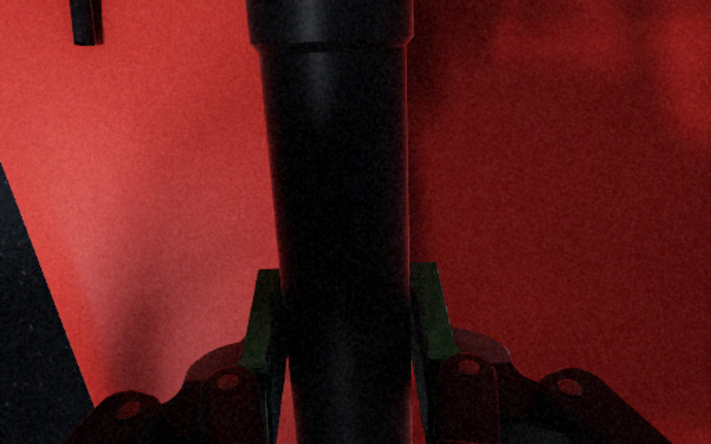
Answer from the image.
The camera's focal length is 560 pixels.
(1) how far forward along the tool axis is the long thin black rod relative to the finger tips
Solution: 81 millimetres
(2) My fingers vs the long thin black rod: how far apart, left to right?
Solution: 92 millimetres to the left
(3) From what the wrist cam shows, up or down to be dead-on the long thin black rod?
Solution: up
